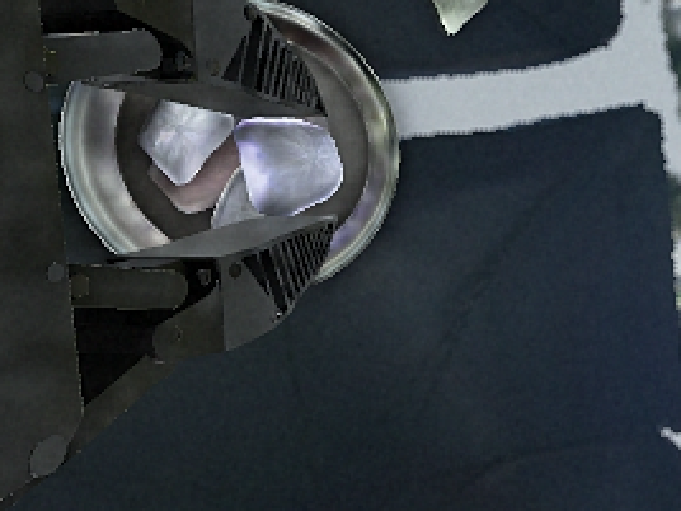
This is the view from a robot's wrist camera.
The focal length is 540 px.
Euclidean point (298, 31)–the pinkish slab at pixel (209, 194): 72 mm
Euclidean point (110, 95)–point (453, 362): 183 mm
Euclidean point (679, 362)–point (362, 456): 212 mm
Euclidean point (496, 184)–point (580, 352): 114 mm
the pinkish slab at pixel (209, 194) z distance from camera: 232 mm
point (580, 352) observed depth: 289 mm
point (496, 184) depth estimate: 265 mm
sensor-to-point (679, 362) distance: 308 mm
